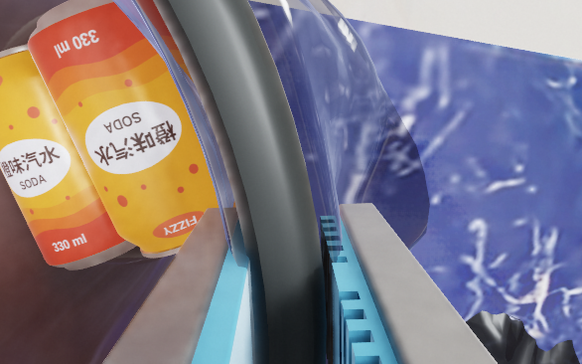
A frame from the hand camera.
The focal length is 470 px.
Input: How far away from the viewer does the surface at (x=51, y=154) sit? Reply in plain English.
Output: The depth of the surface at (x=51, y=154) is 9.1 inches.
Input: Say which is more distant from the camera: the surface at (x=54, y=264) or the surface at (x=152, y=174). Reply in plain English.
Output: From the camera's viewpoint, the farther of the surface at (x=54, y=264) and the surface at (x=152, y=174) is the surface at (x=54, y=264).
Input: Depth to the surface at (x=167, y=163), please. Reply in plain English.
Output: The camera's distance to the surface at (x=167, y=163) comes out to 7.9 inches.
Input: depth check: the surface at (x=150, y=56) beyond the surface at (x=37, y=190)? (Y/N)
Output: N.
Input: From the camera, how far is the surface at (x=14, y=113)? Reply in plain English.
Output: Measured from the camera, the surface at (x=14, y=113) is 8.9 inches away.
